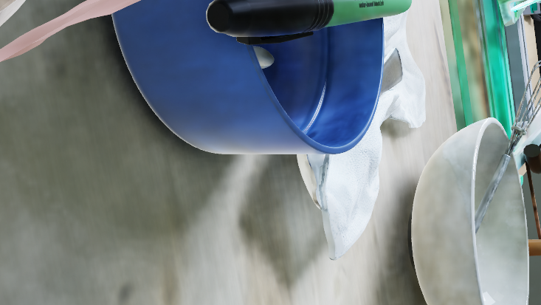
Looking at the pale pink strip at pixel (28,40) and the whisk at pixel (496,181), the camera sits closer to the pale pink strip.
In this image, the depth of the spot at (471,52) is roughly 635 mm.
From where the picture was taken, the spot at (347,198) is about 272 mm away.
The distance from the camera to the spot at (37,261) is 170 mm.
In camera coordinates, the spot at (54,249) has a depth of 175 mm.
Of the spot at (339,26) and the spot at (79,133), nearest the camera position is the spot at (79,133).
